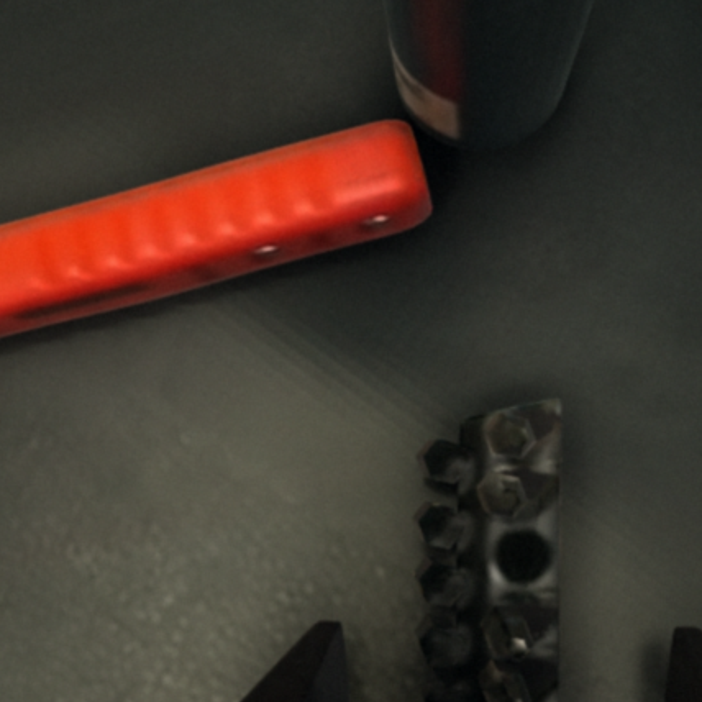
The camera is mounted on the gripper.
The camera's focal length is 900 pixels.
The depth of the black screwdriver bit strip at (489,692) is 109 millimeters.
In this image, the depth of the surface at (446,4) is roughly 90 millimeters.
The camera sees the surface at (2,264) at a depth of 123 millimeters.
From the lens, the surface at (497,456) is about 119 millimeters away.
